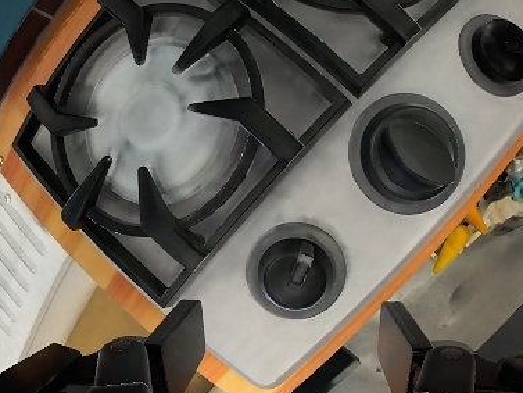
State whether the spot at (230, 84) appears left or right of the gripper.
left
In this image, is the spot at (455, 117) less than 23 centimeters from the tips of the fingers? True or false?
true
fingertips to the stove knob at (287, 285) under 1.5 centimeters? True or false?
false
What's the along-axis gap between the gripper tips and the spot at (230, 84)?
4.6 centimeters
